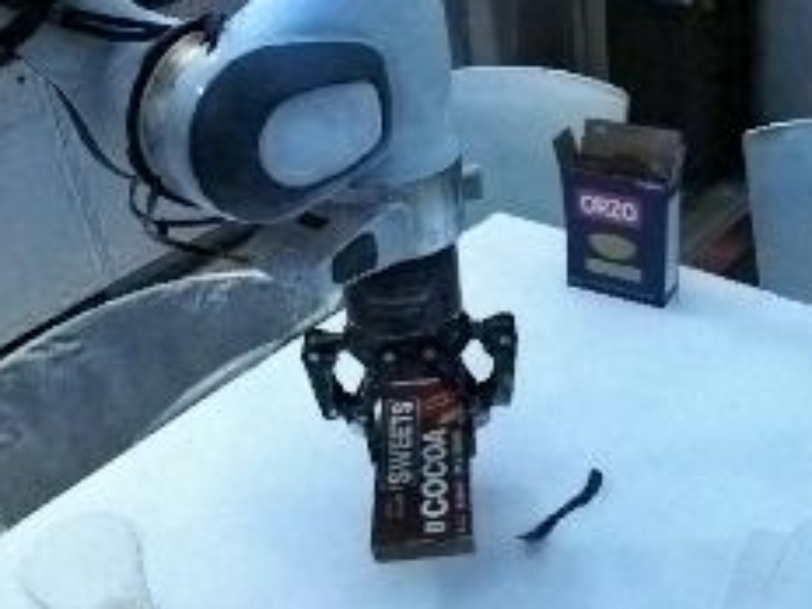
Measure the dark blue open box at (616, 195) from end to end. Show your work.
Actual size ≈ 17.5 cm
Edge pixels: (611, 297), (620, 123)
Size in the image = sqrt((620 - 611)^2 + (297 - 123)^2) = 174 px
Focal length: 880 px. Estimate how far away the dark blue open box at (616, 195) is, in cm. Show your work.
Depth = focal length * actual size / size in the image = 880 * 17.5 / 174 = 88.5 cm
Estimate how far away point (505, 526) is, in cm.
64.1
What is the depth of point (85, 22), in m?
0.409
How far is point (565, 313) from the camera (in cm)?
86.4
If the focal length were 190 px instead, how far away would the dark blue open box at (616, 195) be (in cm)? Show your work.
Depth = focal length * actual size / size in the image = 190 * 17.5 / 174 = 19.1 cm
